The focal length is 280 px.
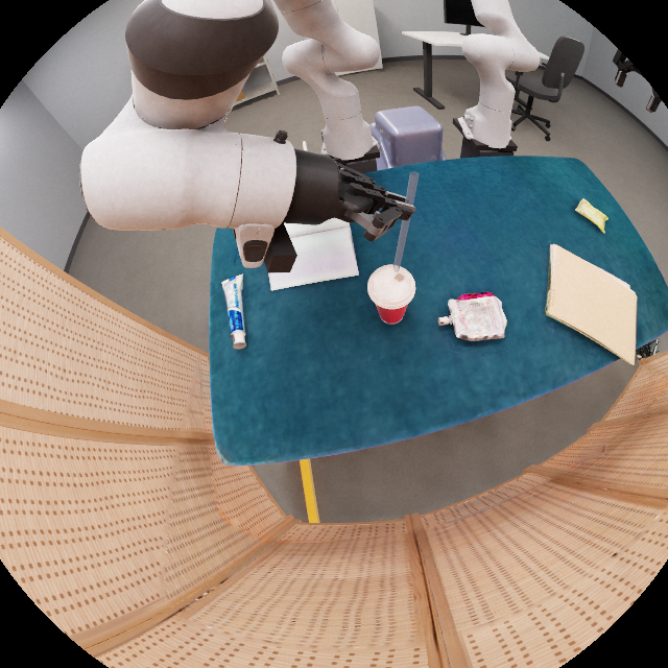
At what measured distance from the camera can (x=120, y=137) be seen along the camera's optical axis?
0.407 ft

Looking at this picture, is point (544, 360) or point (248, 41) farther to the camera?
point (544, 360)

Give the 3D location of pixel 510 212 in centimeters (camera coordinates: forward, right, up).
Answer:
(59.0, 47.4, 32.6)

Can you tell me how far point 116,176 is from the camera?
0.127 metres

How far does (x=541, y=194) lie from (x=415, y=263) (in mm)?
506

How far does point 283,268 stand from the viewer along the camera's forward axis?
275mm

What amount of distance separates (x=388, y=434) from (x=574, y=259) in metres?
0.622

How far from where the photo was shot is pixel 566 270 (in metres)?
0.488

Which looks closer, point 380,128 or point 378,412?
point 378,412

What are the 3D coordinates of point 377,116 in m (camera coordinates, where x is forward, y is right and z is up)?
(0.811, 0.163, 0.817)

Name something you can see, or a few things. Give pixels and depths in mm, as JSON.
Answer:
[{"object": "white lid", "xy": [387, 284], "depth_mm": 451}, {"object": "yellow green snack bag", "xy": [583, 208], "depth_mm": 529}]

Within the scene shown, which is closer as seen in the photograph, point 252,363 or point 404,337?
point 404,337

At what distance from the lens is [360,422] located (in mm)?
499

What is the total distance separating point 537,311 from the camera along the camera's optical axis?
1.625 ft

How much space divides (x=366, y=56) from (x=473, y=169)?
449mm

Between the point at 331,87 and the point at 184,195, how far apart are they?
2.165 ft

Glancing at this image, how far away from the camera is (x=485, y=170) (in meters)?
0.654

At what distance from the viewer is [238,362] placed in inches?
23.20
